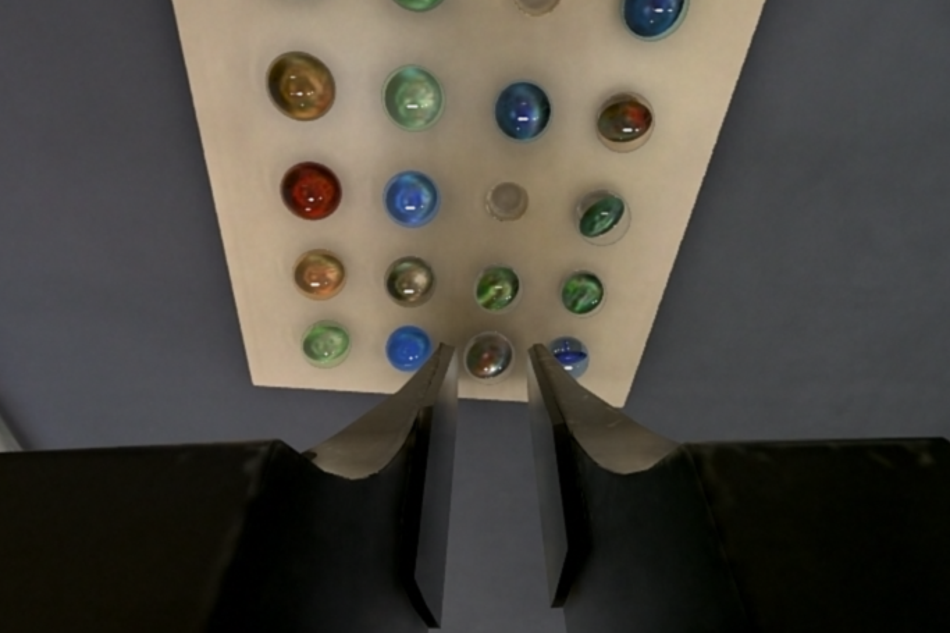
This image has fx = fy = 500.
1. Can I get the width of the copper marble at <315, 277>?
0.014 metres
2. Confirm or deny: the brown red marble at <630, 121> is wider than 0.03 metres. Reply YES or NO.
NO
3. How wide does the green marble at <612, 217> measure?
0.014 metres
